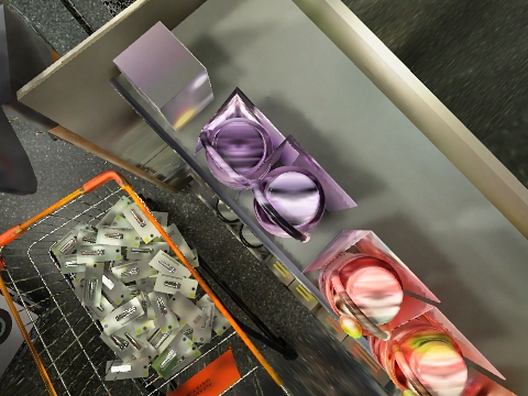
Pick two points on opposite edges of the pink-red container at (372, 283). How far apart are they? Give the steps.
Physical span: about 9.2 cm
Edges: (339, 316), (398, 258)
Apparent span = sqrt((398 - 339)^2 + (316 - 258)^2) = 83 px
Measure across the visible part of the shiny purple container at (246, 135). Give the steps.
Physical span: about 8.9 cm
Edges: (211, 171), (266, 116)
Apparent span = sqrt((266 - 211)^2 + (171 - 116)^2) = 78 px
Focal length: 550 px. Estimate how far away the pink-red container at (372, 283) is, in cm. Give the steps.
Distance = focal length * physical span / apparent span = 550 * 9.2 / 83 = 61.0 cm
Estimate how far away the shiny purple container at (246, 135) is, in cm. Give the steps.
Distance = focal length * physical span / apparent span = 550 * 8.9 / 78 = 62.8 cm
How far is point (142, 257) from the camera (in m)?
1.61
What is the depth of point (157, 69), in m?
0.62
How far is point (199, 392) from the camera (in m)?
1.45
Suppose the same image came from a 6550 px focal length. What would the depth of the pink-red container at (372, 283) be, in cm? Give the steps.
Distance = focal length * physical span / apparent span = 6550 * 9.2 / 83 = 726.0 cm
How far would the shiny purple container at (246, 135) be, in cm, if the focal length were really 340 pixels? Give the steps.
Distance = focal length * physical span / apparent span = 340 * 8.9 / 78 = 38.8 cm
